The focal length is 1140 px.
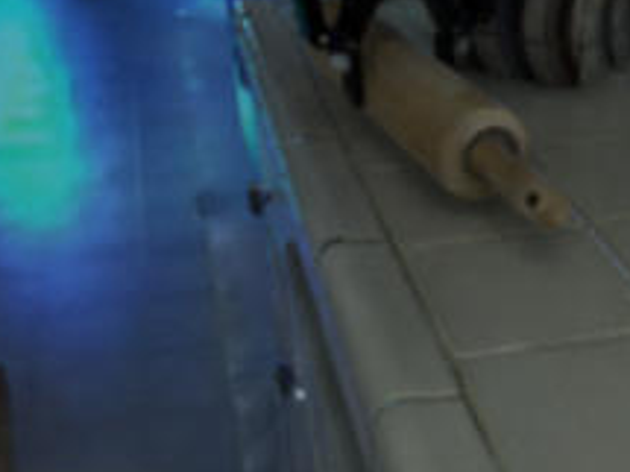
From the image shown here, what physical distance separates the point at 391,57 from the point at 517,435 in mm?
338

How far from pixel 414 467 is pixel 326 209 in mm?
244

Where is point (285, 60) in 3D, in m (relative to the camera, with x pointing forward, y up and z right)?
(0.924, 0.142, -0.023)

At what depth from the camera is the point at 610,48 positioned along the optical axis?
0.842 metres

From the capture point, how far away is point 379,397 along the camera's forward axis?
19.51 inches

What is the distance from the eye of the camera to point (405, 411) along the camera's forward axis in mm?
480

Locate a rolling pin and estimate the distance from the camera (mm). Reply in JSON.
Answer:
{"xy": [464, 130], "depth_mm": 635}

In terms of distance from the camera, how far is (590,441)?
0.458 m

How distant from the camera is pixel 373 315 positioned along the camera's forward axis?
553mm

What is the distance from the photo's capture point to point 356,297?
57.1 cm

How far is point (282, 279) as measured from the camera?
1065mm

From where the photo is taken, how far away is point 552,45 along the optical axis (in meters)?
0.815

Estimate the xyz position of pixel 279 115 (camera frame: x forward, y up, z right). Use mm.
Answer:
(814, 85, -24)
